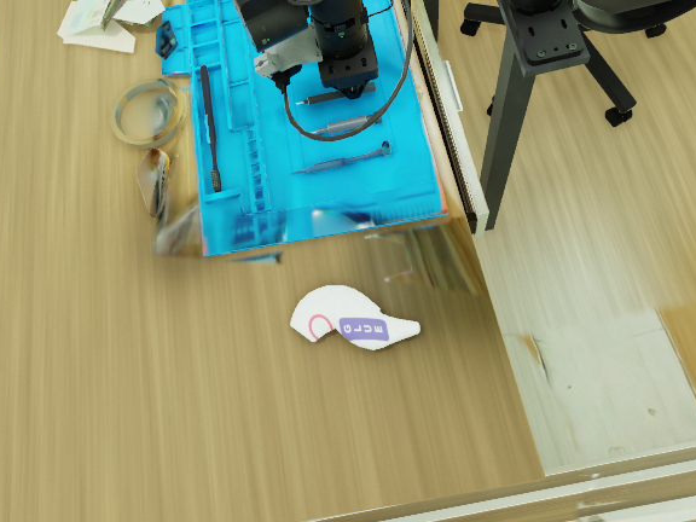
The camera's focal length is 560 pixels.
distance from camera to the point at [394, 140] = 71 centimeters
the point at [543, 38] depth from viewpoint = 71 centimeters
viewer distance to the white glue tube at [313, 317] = 63 centimeters
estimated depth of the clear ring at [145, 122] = 78 centimeters
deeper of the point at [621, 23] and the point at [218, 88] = The point at [621, 23]
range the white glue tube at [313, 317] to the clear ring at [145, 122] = 38 centimeters
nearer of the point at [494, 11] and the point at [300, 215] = The point at [300, 215]
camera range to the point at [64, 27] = 86 centimeters
